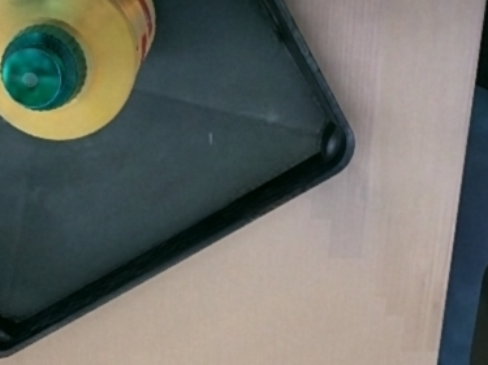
what's the forward distance to the point at (448, 261) from the fingertips along the approach axis
Answer: About 378 mm.
by how far is the point at (82, 346) above or below the gripper axis in the wrist cam image
Answer: Down: 212 mm.
Current distance from fingertips to the point at (159, 133)?
Answer: About 383 mm.
how far do I still have to push forward to be even with the point at (82, 346)
Answer: About 384 mm.
How far is the point at (82, 346) displaced sideways from the gripper fingers?
Answer: Left: 67 mm.
Is the point at (448, 261) leftward or rightward of the gripper?
Answer: Right.
